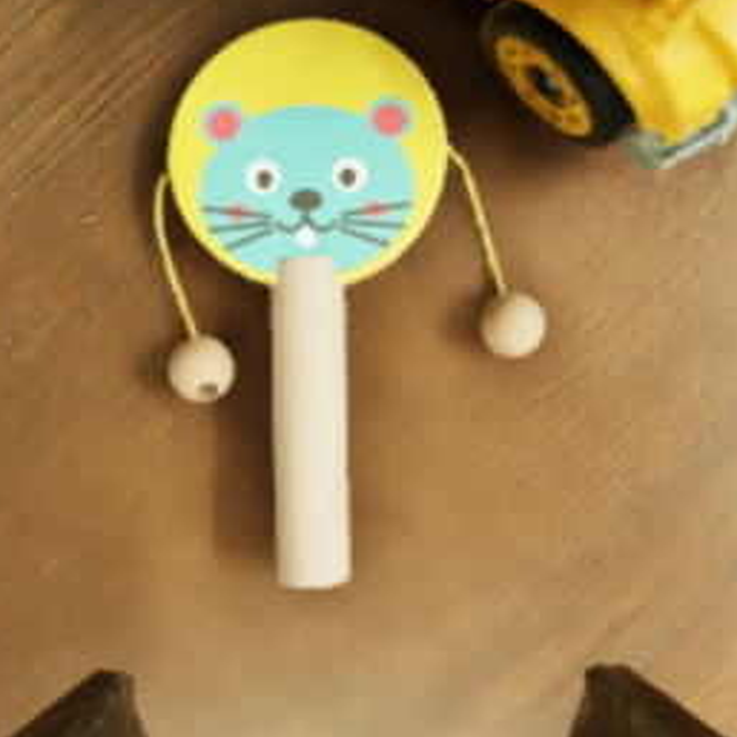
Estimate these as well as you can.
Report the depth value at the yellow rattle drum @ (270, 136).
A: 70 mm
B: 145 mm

B

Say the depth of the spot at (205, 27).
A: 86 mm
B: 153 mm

B

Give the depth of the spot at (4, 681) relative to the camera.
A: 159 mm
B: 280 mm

A

